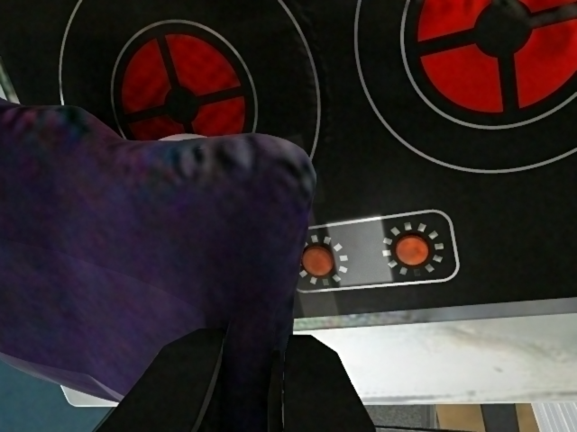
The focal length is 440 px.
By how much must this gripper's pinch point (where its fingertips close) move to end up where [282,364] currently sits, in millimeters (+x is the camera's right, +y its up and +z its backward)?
(7, 0, -6)

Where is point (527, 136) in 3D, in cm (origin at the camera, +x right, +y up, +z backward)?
(7.8, 2.6, -14.5)

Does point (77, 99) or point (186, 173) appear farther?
point (77, 99)

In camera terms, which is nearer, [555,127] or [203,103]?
[555,127]

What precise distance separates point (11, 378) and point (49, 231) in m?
0.33

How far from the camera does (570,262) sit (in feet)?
0.51

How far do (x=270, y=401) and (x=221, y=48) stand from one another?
0.13 m

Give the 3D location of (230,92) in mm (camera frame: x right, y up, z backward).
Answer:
(-22, 46, -165)

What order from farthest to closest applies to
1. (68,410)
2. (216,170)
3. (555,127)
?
(68,410) > (555,127) > (216,170)

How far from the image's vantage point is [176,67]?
0.17m

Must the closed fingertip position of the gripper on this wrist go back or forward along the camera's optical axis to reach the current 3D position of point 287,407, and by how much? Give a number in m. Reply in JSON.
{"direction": "back", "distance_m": 0.025}

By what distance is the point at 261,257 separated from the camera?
0.304ft

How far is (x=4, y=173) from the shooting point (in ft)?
0.38

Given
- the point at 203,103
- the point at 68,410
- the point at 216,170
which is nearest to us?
the point at 216,170

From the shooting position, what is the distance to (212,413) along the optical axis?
0.236 ft

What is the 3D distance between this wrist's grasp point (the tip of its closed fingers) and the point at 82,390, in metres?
0.08

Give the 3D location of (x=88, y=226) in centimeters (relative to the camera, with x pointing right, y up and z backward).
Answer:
(-4.9, -0.3, -10.8)

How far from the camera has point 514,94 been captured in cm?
14.2

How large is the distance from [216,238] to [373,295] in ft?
0.33

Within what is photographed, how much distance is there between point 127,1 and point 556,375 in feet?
0.72

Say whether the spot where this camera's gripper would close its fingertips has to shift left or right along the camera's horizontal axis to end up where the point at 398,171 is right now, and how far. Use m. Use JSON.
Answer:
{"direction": "right", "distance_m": 0.048}

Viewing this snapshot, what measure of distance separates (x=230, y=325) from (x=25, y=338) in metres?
0.08

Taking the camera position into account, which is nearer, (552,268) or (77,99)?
(552,268)

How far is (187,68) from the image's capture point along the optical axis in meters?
0.17

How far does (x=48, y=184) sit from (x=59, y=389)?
37.0cm

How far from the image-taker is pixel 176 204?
0.10 m

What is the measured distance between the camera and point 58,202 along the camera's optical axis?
4.46 inches
